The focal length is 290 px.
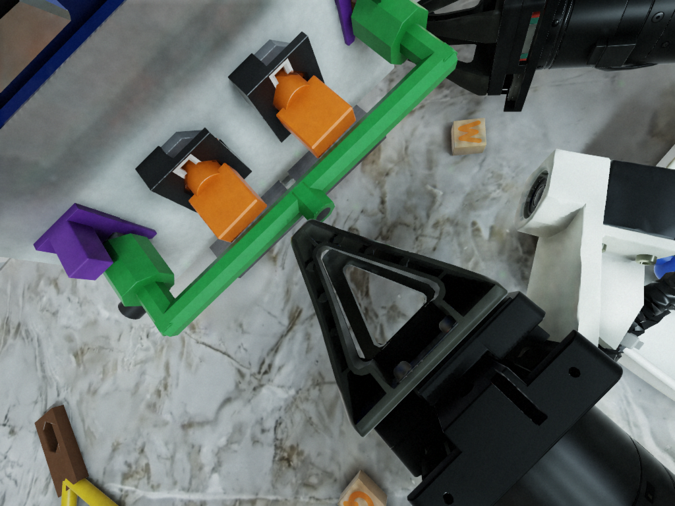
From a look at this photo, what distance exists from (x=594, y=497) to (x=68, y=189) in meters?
0.23

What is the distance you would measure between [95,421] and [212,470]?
157 millimetres

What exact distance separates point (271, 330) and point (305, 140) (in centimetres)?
20.9

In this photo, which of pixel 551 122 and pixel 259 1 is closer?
pixel 259 1

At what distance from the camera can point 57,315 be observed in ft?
1.20

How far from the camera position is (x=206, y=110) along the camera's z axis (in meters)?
0.15

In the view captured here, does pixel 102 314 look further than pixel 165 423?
Yes

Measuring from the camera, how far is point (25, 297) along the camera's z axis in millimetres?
385

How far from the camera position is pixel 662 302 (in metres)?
0.11

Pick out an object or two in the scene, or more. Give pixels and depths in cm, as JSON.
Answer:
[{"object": "long green bar", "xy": [399, 35], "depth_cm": 14.9}, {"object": "handle", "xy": [67, 460], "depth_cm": 30.7}, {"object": "purple bracket", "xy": [87, 248], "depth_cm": 13.7}, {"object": "small wooden block", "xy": [475, 140], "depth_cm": 27.2}]

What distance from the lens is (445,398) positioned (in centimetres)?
9.3

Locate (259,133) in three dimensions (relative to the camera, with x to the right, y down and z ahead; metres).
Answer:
(-0.051, -0.078, 0.189)

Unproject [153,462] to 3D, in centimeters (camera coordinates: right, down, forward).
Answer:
(-19.0, 21.7, 29.9)

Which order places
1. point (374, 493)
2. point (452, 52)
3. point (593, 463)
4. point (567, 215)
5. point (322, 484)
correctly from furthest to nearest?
1. point (322, 484)
2. point (374, 493)
3. point (452, 52)
4. point (567, 215)
5. point (593, 463)

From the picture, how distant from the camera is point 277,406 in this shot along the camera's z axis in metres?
0.28

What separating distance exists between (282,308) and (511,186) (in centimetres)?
25.4

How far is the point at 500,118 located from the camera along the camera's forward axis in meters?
0.29

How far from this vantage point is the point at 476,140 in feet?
0.89
